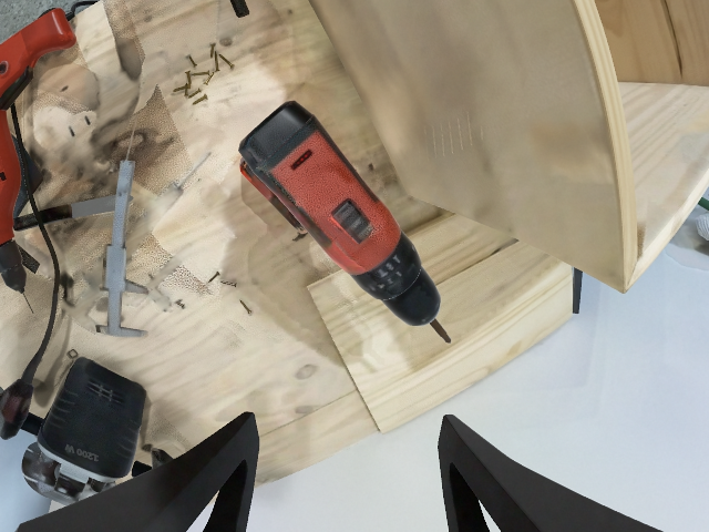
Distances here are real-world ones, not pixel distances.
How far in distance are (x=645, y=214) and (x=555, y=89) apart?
0.430 feet

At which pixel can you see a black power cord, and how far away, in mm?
(29, 369), 323 mm

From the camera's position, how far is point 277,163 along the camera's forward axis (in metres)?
0.20

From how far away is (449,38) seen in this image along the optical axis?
0.21 m

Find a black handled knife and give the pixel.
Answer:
(89, 208)

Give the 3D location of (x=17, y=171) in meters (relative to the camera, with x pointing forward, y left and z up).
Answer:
(0.283, 0.387, 0.109)

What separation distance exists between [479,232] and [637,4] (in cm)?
45.7

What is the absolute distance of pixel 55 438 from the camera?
32.3 centimetres

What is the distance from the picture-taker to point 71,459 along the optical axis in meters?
0.35

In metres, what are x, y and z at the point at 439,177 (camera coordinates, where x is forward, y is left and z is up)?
(0.362, -0.087, 0.091)

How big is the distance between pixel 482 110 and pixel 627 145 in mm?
109

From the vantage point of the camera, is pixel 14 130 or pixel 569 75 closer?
pixel 569 75

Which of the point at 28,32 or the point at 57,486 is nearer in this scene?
the point at 28,32

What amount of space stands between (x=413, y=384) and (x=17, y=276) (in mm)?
611

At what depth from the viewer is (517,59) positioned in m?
0.17

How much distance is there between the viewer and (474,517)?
0.08 metres

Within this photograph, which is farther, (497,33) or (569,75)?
(497,33)

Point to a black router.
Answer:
[109,407]

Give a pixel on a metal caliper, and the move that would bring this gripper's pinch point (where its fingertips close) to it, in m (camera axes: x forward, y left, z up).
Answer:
[116, 277], offset (0.288, 0.295, 0.035)

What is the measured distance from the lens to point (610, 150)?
14.7 centimetres

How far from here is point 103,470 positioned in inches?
14.16

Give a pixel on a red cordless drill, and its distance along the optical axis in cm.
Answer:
(302, 167), 20.4 cm
